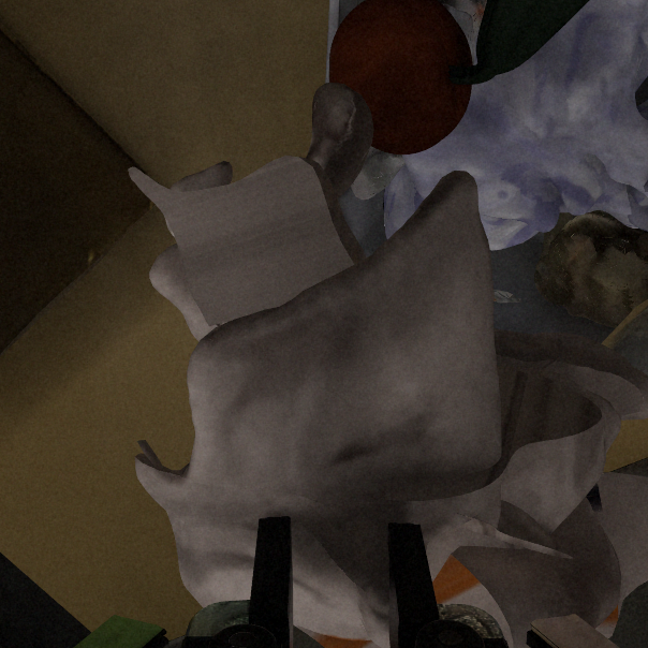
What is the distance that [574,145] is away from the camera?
1.549ft

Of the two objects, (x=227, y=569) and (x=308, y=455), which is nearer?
(x=308, y=455)

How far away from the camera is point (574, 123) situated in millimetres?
456

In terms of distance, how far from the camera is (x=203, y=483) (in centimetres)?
17.9

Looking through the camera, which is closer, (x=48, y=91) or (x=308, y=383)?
(x=308, y=383)

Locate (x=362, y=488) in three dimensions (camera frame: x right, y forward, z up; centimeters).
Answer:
(0.8, 19.4, -3.7)

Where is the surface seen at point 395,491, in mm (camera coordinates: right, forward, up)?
(16, 196, -38)

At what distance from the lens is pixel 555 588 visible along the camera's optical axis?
23.4 cm

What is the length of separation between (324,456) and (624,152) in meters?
0.331

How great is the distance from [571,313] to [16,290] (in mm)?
367

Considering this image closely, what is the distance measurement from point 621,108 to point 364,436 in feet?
1.062

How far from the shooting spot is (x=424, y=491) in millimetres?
197

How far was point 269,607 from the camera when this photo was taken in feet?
0.520

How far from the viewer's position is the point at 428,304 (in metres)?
0.202

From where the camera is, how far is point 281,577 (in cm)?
16.7

